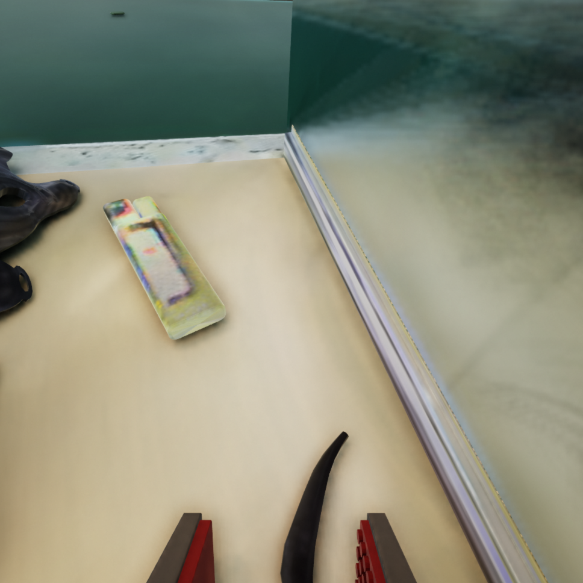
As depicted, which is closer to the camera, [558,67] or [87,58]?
[558,67]

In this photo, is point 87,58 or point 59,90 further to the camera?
point 87,58

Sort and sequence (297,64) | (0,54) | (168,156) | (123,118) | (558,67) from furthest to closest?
(0,54) > (123,118) > (168,156) > (297,64) > (558,67)

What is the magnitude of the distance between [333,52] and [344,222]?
72 mm

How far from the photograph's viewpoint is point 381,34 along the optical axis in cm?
12.1

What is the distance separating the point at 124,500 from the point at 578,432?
0.125 metres

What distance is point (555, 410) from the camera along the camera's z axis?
2.95 inches

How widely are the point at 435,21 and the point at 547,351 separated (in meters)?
0.090

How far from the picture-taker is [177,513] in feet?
0.339

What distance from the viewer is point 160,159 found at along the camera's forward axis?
233 millimetres

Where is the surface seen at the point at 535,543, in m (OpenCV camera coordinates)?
(0.065, 0.067, 0.085)

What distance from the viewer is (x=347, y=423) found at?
12.6 centimetres

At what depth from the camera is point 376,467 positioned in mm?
117

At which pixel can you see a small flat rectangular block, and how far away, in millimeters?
[142,228], 170 millimeters

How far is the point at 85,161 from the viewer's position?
22.5cm

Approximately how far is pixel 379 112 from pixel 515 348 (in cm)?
9.4

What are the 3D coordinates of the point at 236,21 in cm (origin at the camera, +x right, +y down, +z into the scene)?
(-6.8, -33.3, 45.2)

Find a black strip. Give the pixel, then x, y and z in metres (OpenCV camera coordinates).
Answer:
(299, 548), at (0.002, 0.076, 0.094)

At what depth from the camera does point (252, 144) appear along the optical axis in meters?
0.257
